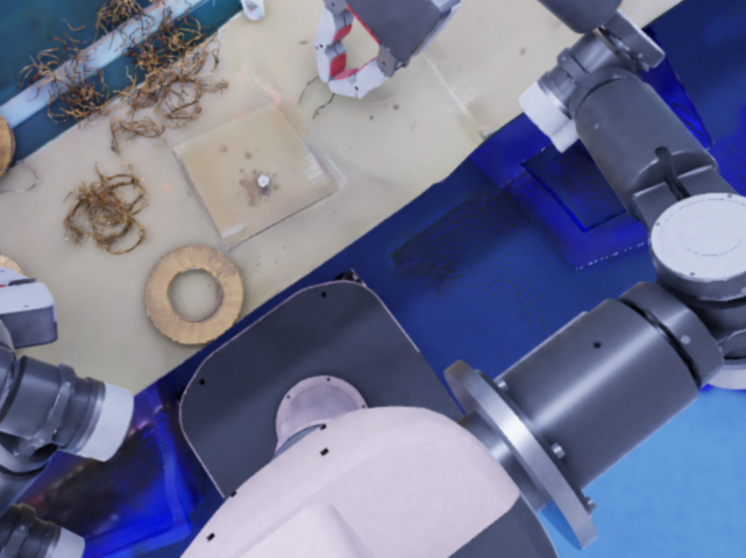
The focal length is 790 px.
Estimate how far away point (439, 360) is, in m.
1.871
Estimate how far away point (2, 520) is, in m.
0.752
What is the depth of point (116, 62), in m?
1.155
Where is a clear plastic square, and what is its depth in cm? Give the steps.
Pixel: (244, 155)
Endpoints: (199, 199), (305, 144)
Size in the image = √((305 - 199)² + (199 - 144)²) = 119 px
Real size ≈ 17.0 cm
Distance = focal length × real size / size in the image = 790 × 17.0 / 119 = 112.9 cm
